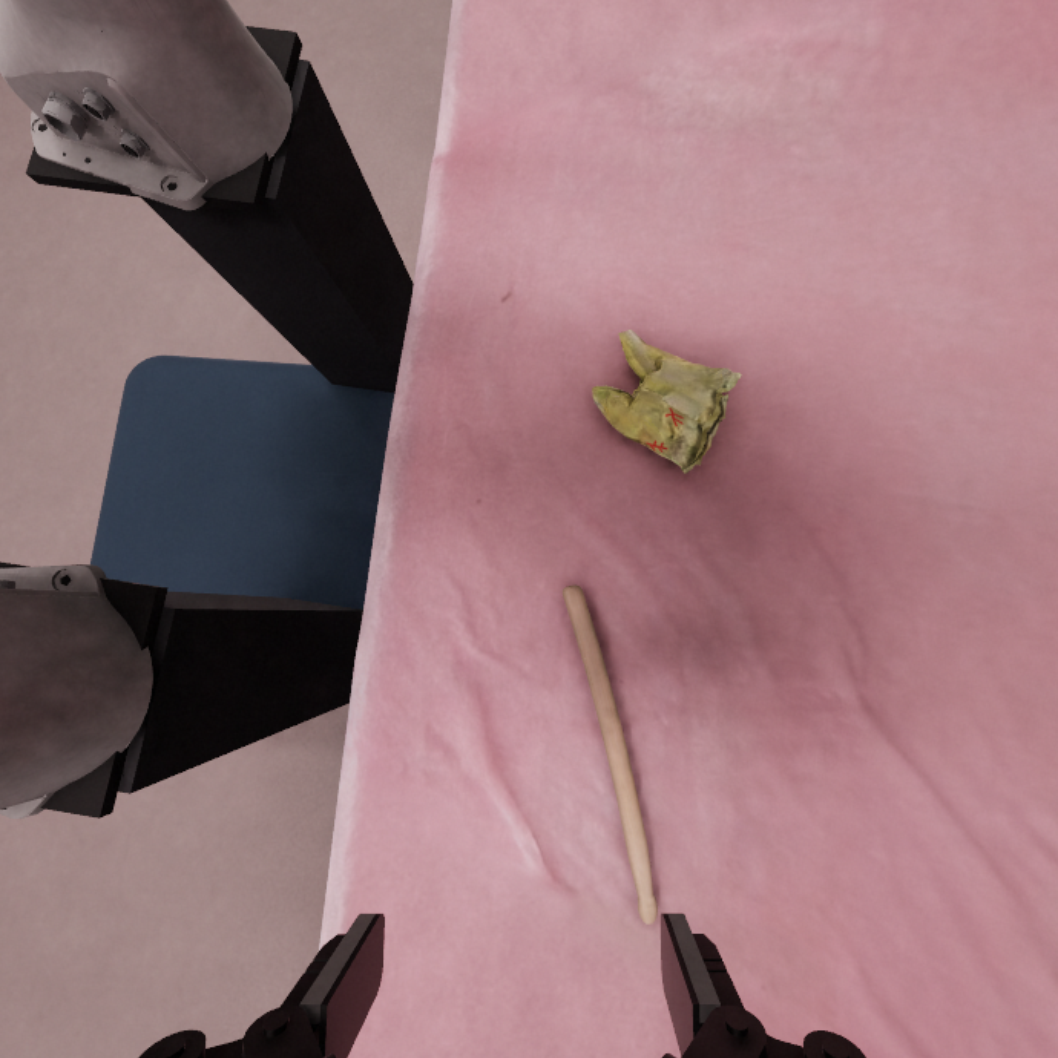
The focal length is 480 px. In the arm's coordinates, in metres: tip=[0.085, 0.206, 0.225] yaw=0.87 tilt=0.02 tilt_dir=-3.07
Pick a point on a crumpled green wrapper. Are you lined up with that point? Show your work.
Crumpled green wrapper: pixel (680, 396)
Spot straight below the gripper: (548, 749)
Error right in the image ≈ 0.098 m
Error up in the image ≈ 0.262 m
Image right, in the arm's axes = (cos(yaw), sin(yaw)) = (cos(0.87), sin(0.87)) = (0.645, 0.764)
Image up, in the arm's axes = (-sin(yaw), cos(yaw)) = (-0.764, 0.645)
Move = error right × image right + error up × image up = 0.098 × (0.645, 0.764) + 0.262 × (-0.764, 0.645) = (-0.137, 0.244) m
New position = tip + move = (0.085, 0.206) + (-0.137, 0.244) = (-0.052, 0.450) m
Distance to move = √((-0.137)² + 0.244²) = 0.280 m
Lined up (within 0.02 m)? 0.280 ≥ 0.02, so no
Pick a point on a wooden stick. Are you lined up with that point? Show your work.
Wooden stick: pixel (575, 598)
Spot straight below the gripper: (548, 749)
Error right in the image ≈ 0.020 m
Error up in the image ≈ 0.113 m
Image right, in the arm's axes = (cos(yaw), sin(yaw)) = (cos(0.87), sin(0.87)) = (0.645, 0.764)
Image up, in the arm's axes = (-sin(yaw), cos(yaw)) = (-0.764, 0.645)
Move = error right × image right + error up × image up = 0.020 × (0.645, 0.764) + 0.113 × (-0.764, 0.645) = (-0.073, 0.088) m
New position = tip + move = (0.085, 0.206) + (-0.073, 0.088) = (0.012, 0.294) m
Distance to move = √((-0.073)² + 0.088²) = 0.114 m
Lined up (within 0.02 m)? 0.114 ≥ 0.02, so no
